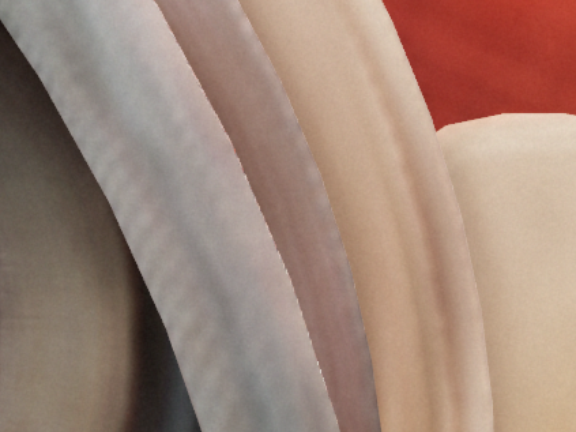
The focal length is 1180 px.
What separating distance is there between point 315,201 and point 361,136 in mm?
15

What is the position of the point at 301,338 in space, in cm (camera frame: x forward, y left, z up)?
(8.1, -0.1, -0.8)

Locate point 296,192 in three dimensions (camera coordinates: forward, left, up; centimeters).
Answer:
(12.8, -0.1, 0.3)

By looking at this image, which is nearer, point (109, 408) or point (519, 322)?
point (519, 322)

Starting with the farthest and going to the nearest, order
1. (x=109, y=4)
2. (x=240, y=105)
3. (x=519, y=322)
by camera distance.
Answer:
(x=519, y=322) → (x=240, y=105) → (x=109, y=4)

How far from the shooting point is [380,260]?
5.57 inches

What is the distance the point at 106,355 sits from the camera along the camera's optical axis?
0.22 m

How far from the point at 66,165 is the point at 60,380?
0.136 feet

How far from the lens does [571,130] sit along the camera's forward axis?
0.480 feet

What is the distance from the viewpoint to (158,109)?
0.08 meters

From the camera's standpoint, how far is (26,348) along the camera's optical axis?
0.22 m

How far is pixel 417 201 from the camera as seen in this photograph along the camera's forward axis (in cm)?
14.1

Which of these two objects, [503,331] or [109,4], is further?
[503,331]

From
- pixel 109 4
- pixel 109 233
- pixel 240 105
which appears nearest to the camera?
pixel 109 4

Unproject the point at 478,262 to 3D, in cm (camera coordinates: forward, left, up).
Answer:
(14.8, -2.4, -0.6)

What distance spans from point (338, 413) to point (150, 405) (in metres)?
0.09

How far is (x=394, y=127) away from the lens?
0.457ft

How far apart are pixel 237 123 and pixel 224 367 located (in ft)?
0.16

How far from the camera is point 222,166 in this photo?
7.9 centimetres

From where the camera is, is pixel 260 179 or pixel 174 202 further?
pixel 260 179

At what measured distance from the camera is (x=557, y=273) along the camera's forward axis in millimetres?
148

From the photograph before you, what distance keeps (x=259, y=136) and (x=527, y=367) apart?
4.9 centimetres

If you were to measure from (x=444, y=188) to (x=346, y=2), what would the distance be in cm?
2.5
